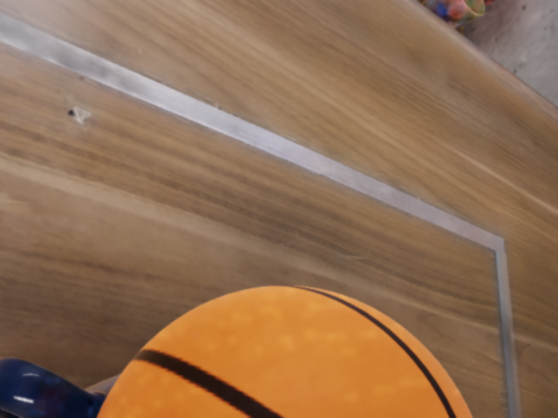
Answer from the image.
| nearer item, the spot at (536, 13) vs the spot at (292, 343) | the spot at (292, 343) |
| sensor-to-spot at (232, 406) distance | 11.8 centimetres |
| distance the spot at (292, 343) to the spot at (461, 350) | 38.1 centimetres |
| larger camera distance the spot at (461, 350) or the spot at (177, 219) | the spot at (461, 350) |
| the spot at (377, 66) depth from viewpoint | 51.6 centimetres |
